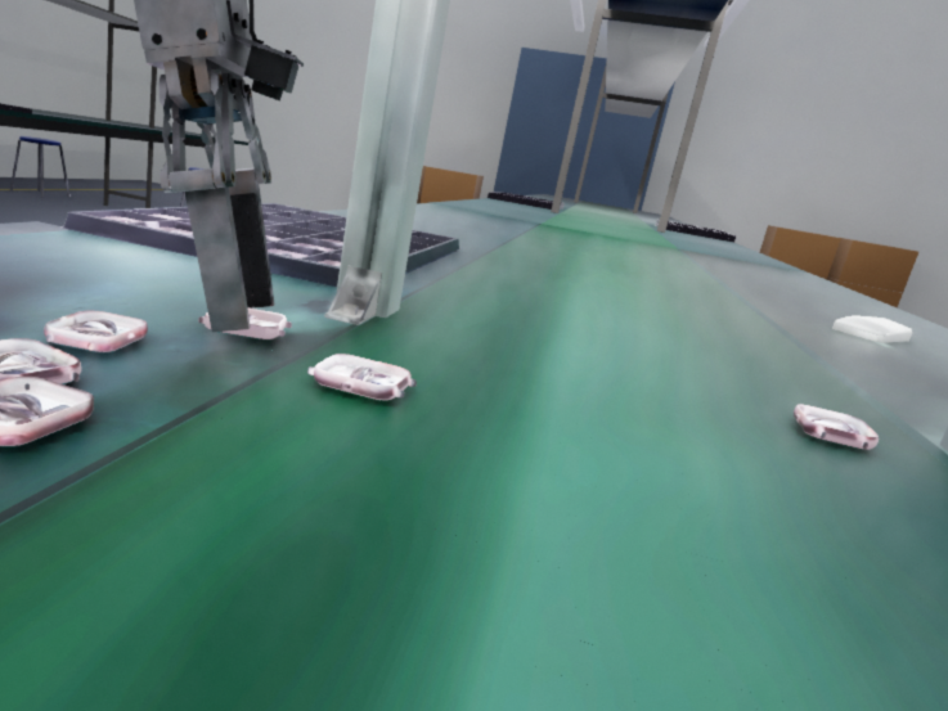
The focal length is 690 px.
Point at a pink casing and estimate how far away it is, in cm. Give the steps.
Location: (392, 381)
Opposite edges: (315, 365), (406, 388)
Apparent size = sqrt((406 - 315)^2 + (388 - 365)^2) = 94 px
True size: about 4.9 cm
Depth = focal length * true size / apparent size = 690 * 4.9 / 94 = 36.0 cm
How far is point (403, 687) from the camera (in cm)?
16.5
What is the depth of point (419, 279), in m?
0.727
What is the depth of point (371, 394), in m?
0.347
